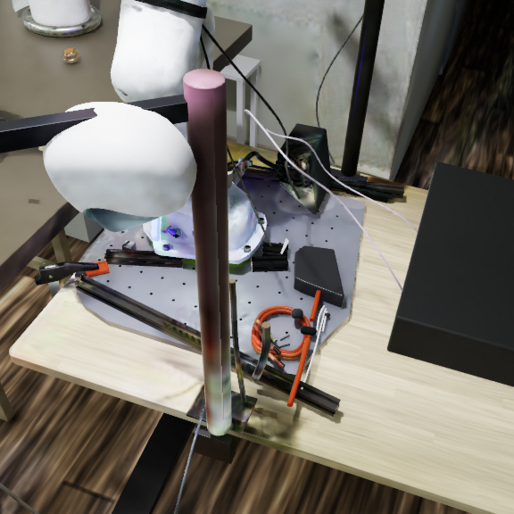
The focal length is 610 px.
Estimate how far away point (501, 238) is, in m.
1.10
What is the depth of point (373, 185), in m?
1.28
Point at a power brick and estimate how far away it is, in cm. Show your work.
Pixel: (315, 263)
Edge pixels: (293, 272), (340, 278)
Size in the image = √((340 - 293)² + (278 - 272)²) = 47 px
Real size ≈ 8.2 cm
Distance from the camera = focal length · real size / size in the image = 610 · 8.2 / 47 = 106.4 cm
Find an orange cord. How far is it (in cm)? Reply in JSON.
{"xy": [307, 335], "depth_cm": 97.2}
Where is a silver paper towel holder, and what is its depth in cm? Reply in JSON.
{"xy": [30, 21], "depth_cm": 144.0}
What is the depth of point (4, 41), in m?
1.41
